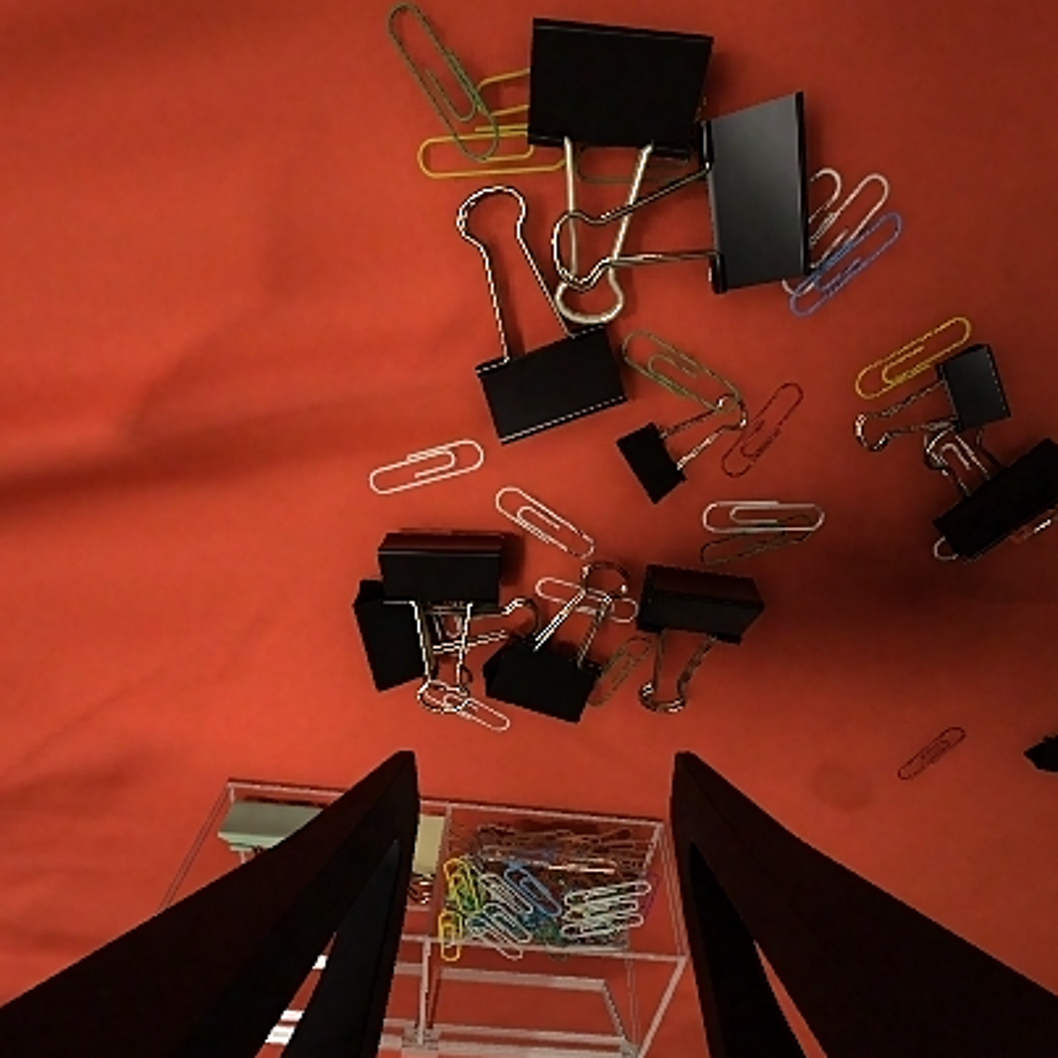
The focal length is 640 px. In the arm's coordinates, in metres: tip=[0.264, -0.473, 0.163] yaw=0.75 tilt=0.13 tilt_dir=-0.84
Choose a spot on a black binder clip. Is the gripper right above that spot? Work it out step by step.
Black binder clip: at (418, 573)
Going straight down, the gripper lands at: (547, 555)
Gap right in the picture ~ -0.034 m
Gap up in the picture ~ 0.003 m
Picture right, in the arm's axes = (cos(yaw), sin(yaw)) = (cos(0.75), sin(0.75)) = (0.732, 0.682)
Picture up, in the arm's axes = (-sin(yaw), cos(yaw)) = (-0.682, 0.732)
Move = gap right * picture right + gap up * picture up = -0.034 * (0.732, 0.682) + 0.003 * (-0.682, 0.732) = (-0.027, -0.021) m
Target = tip + move = (0.264, -0.473) + (-0.027, -0.021) = (0.237, -0.494) m
Distance to move = sqrt((-0.027)**2 + (-0.021)**2) = 0.034 m
Lined up (within 0.02 m)? 0.034 >= 0.02, so no
